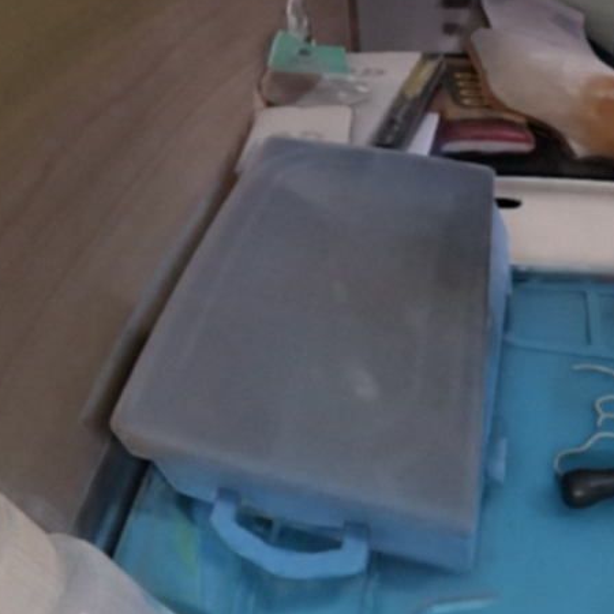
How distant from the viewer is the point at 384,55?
0.402 m

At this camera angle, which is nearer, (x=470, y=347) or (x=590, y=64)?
(x=470, y=347)

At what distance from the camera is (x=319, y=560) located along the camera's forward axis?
15.0 cm

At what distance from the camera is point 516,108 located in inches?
13.67

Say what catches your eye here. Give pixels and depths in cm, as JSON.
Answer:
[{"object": "blue parts box", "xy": [459, 557], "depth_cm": 15.2}, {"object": "white orange bag", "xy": [587, 107], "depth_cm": 32.1}]

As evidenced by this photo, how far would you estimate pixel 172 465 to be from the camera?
0.175 meters

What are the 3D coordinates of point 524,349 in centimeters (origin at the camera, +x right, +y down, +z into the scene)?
(8.7, 1.6, 22.2)

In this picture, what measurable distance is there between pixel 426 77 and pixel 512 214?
0.151 metres

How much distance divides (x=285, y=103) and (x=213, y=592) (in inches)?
10.46

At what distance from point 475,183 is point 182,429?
0.159 metres

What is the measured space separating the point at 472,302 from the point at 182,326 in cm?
10.0

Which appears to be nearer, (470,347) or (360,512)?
(360,512)

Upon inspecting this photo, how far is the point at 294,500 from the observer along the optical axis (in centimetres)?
15.9

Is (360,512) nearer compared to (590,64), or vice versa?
(360,512)

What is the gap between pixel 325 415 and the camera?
0.166 meters

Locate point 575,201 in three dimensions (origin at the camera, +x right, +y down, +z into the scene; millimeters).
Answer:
(142, -62, 289)

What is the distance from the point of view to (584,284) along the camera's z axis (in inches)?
9.49

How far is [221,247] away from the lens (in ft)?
0.741
